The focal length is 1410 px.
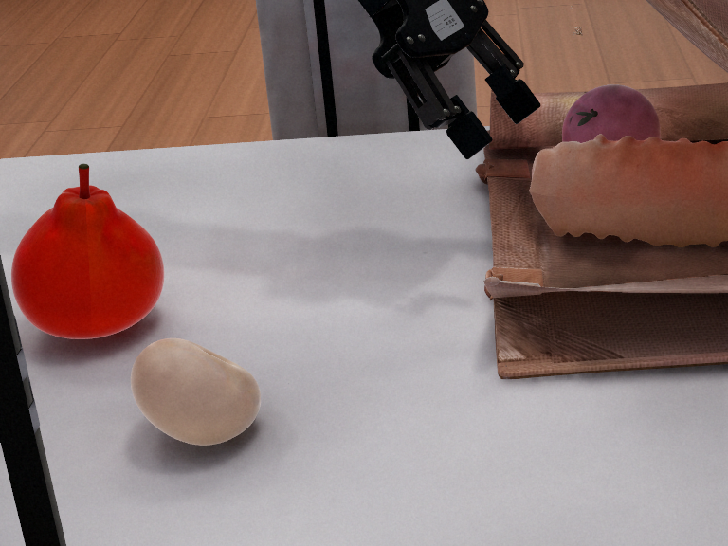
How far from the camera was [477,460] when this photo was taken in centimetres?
65.5

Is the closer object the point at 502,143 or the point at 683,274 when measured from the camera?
the point at 683,274

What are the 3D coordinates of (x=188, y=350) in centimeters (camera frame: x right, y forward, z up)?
(-8.3, 66.8, -3.7)

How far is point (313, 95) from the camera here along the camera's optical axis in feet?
4.265

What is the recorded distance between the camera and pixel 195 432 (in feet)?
2.179

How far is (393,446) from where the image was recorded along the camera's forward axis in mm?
672

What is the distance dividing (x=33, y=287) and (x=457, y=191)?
1.022ft

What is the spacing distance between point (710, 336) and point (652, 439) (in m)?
0.096

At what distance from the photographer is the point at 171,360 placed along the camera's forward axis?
2.167 ft

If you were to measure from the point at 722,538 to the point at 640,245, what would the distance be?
28.7cm

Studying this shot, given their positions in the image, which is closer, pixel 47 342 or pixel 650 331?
pixel 650 331

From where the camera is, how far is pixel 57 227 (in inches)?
30.35

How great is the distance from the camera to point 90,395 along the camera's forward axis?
74.4cm

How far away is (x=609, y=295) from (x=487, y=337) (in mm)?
73

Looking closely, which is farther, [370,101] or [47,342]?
[370,101]

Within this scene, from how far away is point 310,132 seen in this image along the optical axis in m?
1.315

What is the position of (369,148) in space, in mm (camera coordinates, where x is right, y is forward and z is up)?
(4, 1046, 92)
